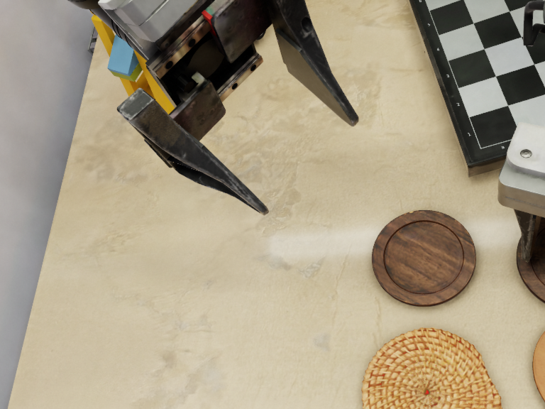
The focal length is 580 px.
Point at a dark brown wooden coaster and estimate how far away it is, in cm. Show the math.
Location: (428, 265)
Opposite edges: (372, 258), (475, 258)
Size in pixels = 475 - 372 = 103 px
Real size ≈ 9.0 cm
Distance from the camera = focal length × real size / size in pixels = 580 × 9.0 / 103 = 50.7 cm
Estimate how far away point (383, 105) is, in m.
0.607
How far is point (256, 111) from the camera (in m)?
0.659
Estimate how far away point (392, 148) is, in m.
0.582
